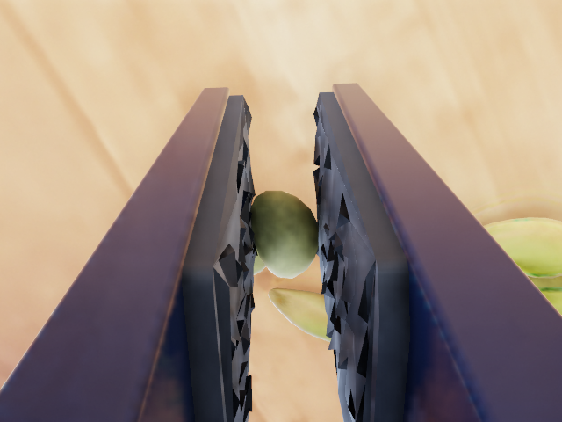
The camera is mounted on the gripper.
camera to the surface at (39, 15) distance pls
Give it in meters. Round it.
0.11 meters

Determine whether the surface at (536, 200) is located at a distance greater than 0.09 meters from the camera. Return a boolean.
True

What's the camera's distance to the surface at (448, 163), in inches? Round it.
5 inches

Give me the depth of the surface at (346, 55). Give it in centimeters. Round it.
11 centimeters

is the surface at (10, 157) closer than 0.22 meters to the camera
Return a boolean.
True

